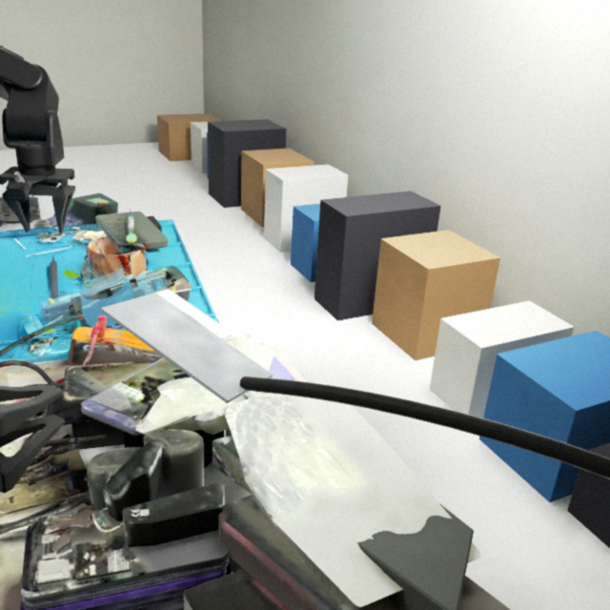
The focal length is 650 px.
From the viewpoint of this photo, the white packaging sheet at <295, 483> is 51.3 centimetres away.
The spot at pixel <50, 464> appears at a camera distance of 64.6 centimetres.
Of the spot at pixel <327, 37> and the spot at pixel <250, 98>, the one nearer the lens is the spot at pixel <327, 37>.
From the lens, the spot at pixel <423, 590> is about 44.2 centimetres away.
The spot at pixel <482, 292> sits 88.9 centimetres from the camera.
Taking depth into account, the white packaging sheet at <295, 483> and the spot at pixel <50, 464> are 28.0 centimetres apart.
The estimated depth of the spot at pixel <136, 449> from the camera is 57.3 centimetres.
